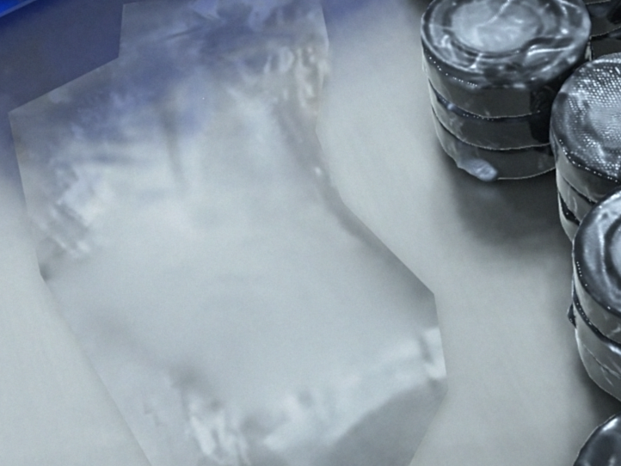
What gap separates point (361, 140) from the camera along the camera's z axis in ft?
2.757

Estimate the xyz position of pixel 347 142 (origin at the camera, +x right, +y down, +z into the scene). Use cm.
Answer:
(1.8, -4.3, 84.1)

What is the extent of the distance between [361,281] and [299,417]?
2.93 inches

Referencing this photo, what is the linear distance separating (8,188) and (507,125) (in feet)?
0.813

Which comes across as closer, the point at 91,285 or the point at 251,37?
the point at 91,285

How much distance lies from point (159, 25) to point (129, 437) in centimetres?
24.5

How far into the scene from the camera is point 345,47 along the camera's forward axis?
0.880m

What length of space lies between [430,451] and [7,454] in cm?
18.3

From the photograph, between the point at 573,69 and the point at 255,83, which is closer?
the point at 573,69

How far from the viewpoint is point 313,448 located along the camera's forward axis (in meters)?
0.735

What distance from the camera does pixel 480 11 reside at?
793 mm

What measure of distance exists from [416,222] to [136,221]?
0.132 m

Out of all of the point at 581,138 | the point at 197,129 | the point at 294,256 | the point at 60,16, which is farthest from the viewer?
the point at 60,16

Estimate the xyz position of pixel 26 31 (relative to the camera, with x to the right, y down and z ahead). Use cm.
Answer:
(-14.9, -10.6, 92.2)

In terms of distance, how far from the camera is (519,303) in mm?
769

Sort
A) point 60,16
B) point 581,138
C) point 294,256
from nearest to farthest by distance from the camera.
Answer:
point 581,138
point 294,256
point 60,16

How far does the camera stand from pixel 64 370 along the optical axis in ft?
2.569

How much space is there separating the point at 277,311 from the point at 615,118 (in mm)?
170

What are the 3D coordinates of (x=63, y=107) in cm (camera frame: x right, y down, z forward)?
(-12.4, -6.3, 88.0)

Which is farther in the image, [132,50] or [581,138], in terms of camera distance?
[132,50]

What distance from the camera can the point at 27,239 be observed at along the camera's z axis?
83.3 cm

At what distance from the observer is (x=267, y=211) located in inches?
32.20

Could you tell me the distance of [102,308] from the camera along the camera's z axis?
0.799 meters
